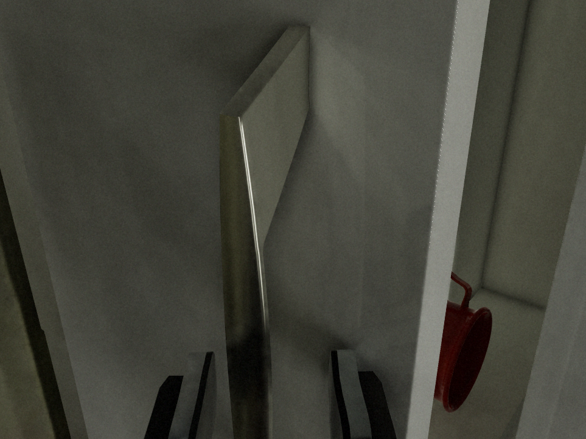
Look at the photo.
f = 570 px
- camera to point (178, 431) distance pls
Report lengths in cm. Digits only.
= 13
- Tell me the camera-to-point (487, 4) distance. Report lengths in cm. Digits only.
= 13
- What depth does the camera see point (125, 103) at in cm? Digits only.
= 19
